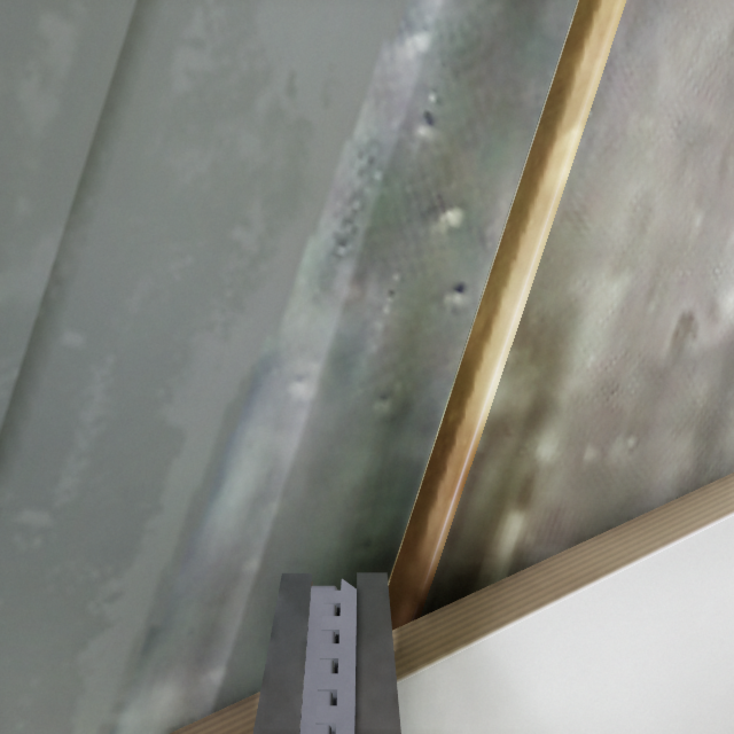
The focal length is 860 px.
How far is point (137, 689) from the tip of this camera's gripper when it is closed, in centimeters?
3.0

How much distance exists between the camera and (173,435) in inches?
4.29

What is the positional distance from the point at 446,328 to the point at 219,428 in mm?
37

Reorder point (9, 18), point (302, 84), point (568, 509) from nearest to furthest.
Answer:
point (9, 18) < point (302, 84) < point (568, 509)

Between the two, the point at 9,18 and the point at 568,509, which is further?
the point at 568,509

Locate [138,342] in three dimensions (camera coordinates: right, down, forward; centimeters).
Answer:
(-2.8, -0.3, 10.4)

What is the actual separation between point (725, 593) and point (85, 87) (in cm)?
11.9

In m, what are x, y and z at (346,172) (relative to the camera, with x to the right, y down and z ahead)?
(-0.003, -0.026, 0.115)

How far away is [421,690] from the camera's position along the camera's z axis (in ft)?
0.36

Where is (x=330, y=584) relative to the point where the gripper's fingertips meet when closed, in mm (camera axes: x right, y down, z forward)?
(-1, 1, 20)

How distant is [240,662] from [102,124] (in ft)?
0.24

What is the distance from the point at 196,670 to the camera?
0.384 ft

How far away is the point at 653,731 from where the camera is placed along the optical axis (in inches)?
5.00

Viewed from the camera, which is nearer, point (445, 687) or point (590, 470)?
point (445, 687)

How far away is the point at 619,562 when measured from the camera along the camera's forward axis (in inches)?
5.17

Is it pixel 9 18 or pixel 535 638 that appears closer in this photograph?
pixel 9 18

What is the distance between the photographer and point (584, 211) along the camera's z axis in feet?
0.46

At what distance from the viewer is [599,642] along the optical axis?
0.12 meters

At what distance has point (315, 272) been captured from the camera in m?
0.12

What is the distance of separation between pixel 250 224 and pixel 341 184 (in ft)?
0.05

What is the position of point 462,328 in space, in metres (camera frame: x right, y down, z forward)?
(0.014, -0.006, 0.129)

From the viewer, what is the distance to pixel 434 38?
0.383 feet

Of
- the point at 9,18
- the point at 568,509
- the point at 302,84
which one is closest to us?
the point at 9,18

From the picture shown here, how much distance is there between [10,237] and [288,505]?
50mm

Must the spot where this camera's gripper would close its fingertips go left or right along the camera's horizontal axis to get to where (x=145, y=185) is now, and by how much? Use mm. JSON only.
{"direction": "left", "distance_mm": 22}
